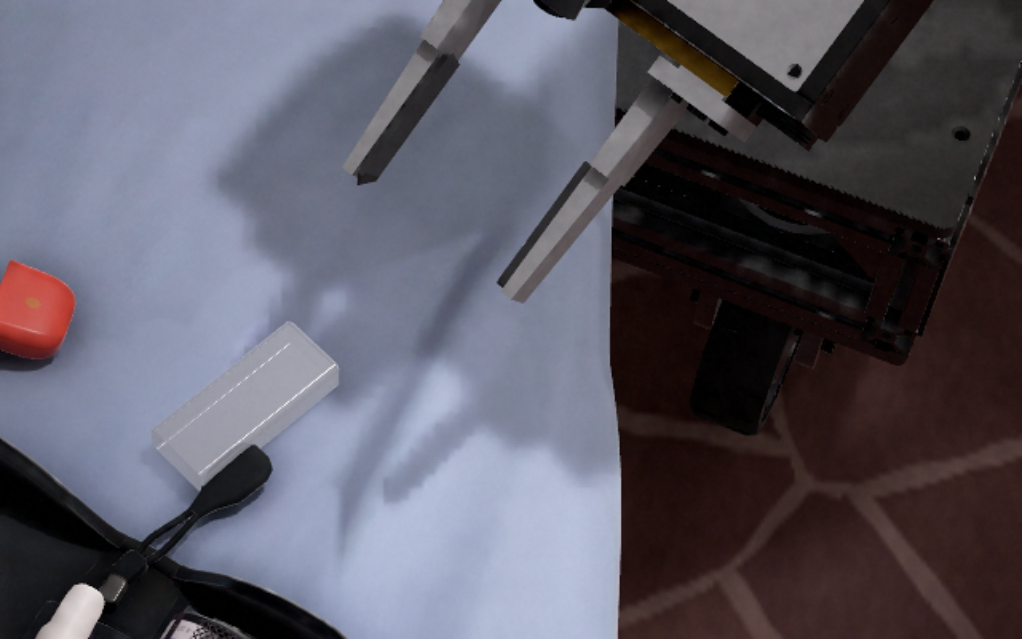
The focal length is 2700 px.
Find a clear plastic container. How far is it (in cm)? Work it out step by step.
Location: (213, 443)
Endpoints: (172, 464), (320, 348)
Apparent size = sqrt((320 - 172)**2 + (464 - 348)**2) = 188 px
Actual size ~ 6.1 cm
Distance = focal length * actual size / apparent size = 2700 * 6.1 / 188 = 87.6 cm
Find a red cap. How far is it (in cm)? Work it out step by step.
Location: (42, 313)
Endpoints: (18, 355), (45, 273)
Apparent size = sqrt((45 - 18)**2 + (355 - 273)**2) = 86 px
Actual size ~ 2.9 cm
Distance = focal length * actual size / apparent size = 2700 * 2.9 / 86 = 91.0 cm
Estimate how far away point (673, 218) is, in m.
1.49
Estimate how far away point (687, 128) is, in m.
1.39
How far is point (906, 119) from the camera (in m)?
1.40
